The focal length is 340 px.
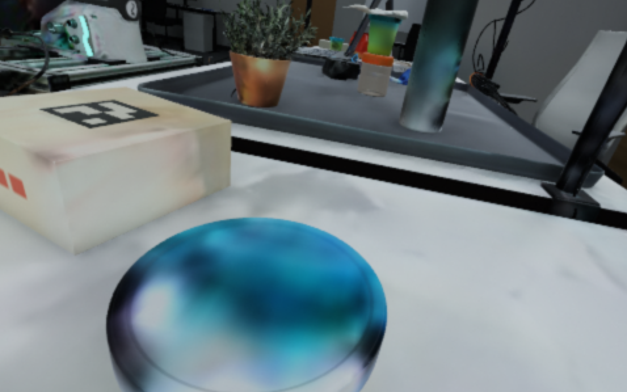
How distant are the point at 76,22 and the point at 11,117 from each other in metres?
0.64

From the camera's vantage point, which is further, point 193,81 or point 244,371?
point 193,81

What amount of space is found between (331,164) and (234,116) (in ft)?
0.48

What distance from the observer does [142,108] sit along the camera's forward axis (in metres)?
0.29

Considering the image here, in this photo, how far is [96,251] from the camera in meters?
0.22

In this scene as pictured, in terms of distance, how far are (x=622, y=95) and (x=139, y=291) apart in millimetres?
431

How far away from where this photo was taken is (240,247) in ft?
0.37

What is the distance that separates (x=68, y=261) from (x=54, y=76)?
1.707ft

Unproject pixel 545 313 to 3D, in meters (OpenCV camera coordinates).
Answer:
(0.149, 0.075, 0.211)

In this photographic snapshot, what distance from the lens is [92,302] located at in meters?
0.19

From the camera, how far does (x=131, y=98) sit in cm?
30.7

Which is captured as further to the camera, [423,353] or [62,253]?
[62,253]

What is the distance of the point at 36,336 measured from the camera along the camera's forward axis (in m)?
0.17

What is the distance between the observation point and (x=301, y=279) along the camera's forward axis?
102mm

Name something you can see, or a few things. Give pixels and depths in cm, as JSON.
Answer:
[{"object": "tub", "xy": [384, 33], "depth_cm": 70.7}, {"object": "beige box", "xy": [147, 159], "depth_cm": 23.4}, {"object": "black flask", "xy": [437, 51], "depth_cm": 47.2}, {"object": "potted plant", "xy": [259, 58], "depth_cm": 49.0}]

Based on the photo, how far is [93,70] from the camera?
665mm

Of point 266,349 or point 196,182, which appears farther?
point 196,182

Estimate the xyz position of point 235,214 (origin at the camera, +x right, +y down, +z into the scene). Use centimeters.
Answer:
(-6.0, 1.4, 27.6)
